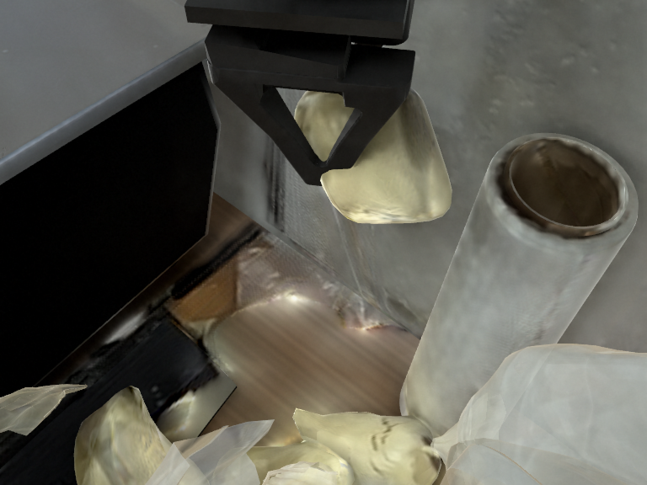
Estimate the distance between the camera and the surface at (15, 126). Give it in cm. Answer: 34.2
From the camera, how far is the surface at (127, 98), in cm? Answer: 36.9
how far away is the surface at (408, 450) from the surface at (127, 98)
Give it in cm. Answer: 23.7
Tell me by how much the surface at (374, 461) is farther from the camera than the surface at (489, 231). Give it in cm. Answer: 10.0
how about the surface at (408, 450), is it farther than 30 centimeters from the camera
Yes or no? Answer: Yes.
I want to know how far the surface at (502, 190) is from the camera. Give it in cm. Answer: 31.6
